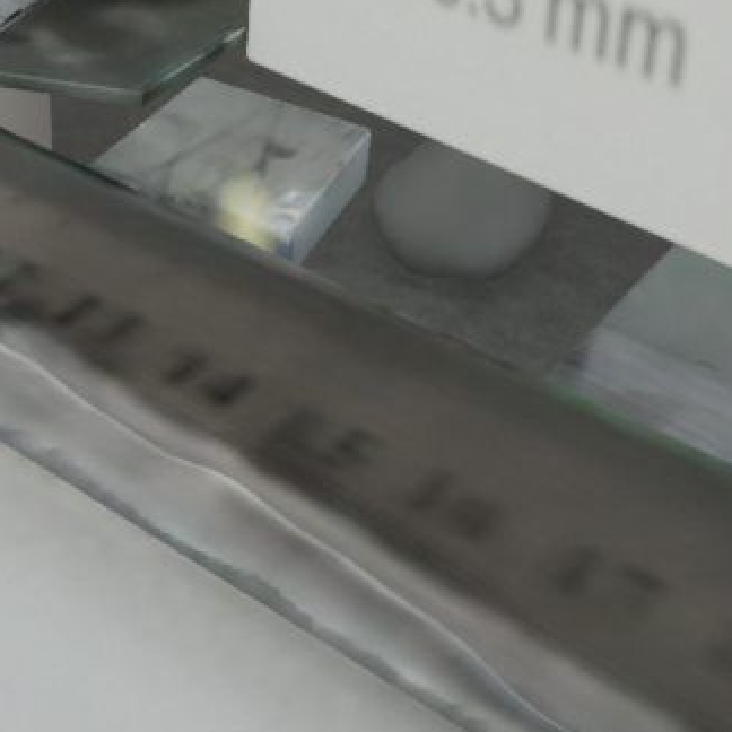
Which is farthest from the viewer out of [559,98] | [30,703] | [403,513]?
[559,98]

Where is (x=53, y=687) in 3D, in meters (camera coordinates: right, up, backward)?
(-0.014, -0.014, -0.055)

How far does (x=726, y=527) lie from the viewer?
8.3 cm

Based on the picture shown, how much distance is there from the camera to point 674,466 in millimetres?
87

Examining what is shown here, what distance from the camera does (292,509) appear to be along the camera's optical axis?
80 millimetres

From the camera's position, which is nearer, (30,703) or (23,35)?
(30,703)

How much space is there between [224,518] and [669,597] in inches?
1.10

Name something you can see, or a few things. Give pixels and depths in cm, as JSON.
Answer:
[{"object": "dark rectangular sheet", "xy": [129, 39], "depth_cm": 12.5}]

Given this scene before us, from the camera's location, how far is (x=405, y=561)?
0.08 meters

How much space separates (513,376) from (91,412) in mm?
31

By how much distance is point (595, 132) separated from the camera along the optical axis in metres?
0.11

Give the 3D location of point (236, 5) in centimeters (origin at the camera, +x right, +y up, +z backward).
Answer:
(-1.4, 3.9, -13.3)

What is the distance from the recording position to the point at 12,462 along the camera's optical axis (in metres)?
0.07

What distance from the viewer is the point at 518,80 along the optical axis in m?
0.11

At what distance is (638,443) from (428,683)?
0.03m

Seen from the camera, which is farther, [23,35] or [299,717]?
[23,35]

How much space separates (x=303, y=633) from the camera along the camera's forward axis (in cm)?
6.2
